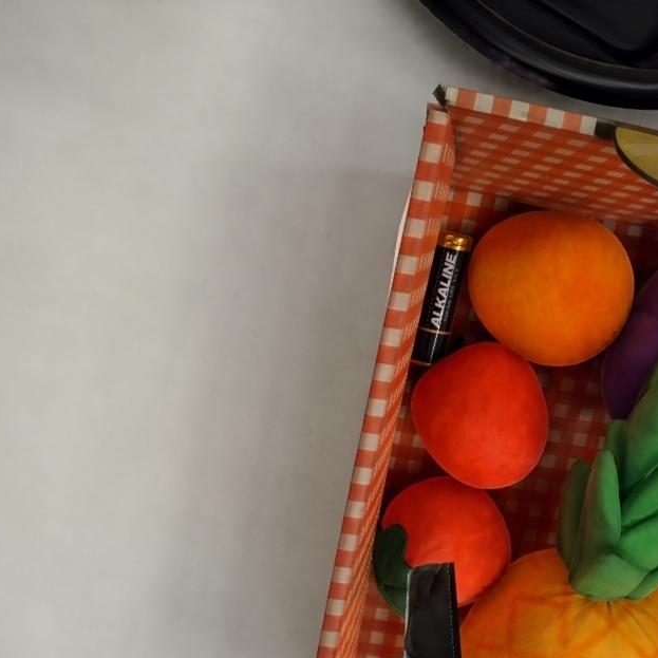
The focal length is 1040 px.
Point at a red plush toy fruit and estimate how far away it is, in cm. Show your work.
Location: (499, 421)
Opposite edges: (449, 354), (518, 480)
Size in the image = sqrt((518 - 449)**2 + (480 - 354)**2) = 144 px
True size ~ 5.1 cm
Depth = focal length * true size / size in the image = 1040 * 5.1 / 144 = 36.8 cm
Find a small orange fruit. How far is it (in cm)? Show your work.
Location: (571, 306)
Opposite edges: (469, 288), (633, 288)
Size in the image = 633 - 469 = 164 px
True size ~ 5.8 cm
Depth = focal length * true size / size in the image = 1040 * 5.8 / 164 = 36.8 cm
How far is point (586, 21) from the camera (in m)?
0.383
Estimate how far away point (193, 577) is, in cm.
41.3
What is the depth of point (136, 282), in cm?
38.1
